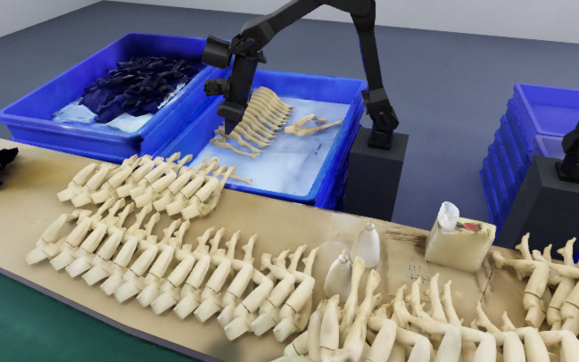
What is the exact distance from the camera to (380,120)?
1.018 metres

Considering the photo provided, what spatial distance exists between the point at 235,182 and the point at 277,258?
0.421 m

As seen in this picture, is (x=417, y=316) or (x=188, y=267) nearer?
(x=417, y=316)

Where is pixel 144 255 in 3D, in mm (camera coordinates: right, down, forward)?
(-256, 131, 702)

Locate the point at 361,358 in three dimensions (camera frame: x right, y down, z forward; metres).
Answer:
(0.097, 0.240, 0.545)

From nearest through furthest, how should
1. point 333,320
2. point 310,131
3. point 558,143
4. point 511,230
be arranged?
point 333,320 < point 511,230 < point 310,131 < point 558,143

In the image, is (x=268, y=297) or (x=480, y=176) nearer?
(x=268, y=297)

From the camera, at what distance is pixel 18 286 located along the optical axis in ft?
2.537

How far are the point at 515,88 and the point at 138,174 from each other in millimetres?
1835

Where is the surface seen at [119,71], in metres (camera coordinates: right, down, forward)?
(-0.598, -0.385, 1.411)

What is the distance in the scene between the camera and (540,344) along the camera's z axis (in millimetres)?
518

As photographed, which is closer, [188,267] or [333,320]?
[333,320]

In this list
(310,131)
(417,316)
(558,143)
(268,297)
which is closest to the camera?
(417,316)

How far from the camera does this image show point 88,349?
0.671 meters

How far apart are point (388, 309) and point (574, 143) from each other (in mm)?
617

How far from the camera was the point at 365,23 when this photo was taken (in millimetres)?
885

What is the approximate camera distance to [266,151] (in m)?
1.248

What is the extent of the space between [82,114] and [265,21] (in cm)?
70.9

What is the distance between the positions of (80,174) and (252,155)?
1.545 ft

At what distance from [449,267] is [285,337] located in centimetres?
34.4

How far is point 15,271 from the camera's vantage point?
2.456 ft

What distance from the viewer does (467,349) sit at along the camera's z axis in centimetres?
54.6

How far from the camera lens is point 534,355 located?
1.680 feet
